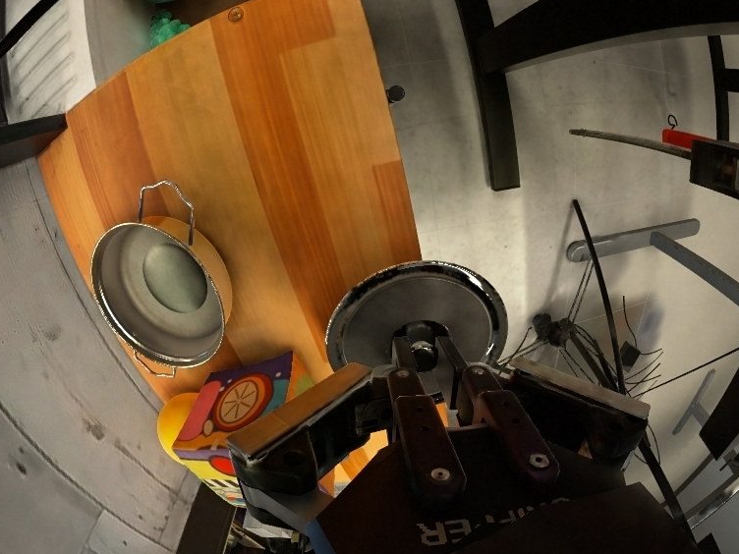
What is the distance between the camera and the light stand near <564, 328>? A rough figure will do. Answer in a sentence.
Judging by eye, the light stand near <564, 328> is 75 cm from the camera.

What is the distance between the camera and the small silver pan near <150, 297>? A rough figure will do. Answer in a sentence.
Judging by eye, the small silver pan near <150, 297> is 19 cm from the camera.

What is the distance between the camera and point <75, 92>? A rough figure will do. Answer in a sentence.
Judging by eye, point <75, 92> is 12 cm from the camera.

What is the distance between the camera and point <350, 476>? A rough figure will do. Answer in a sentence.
Judging by eye, point <350, 476> is 29 cm from the camera.

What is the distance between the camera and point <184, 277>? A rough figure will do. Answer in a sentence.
Judging by eye, point <184, 277> is 18 cm from the camera.

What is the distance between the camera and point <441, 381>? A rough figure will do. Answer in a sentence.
Judging by eye, point <441, 381> is 15 cm from the camera.

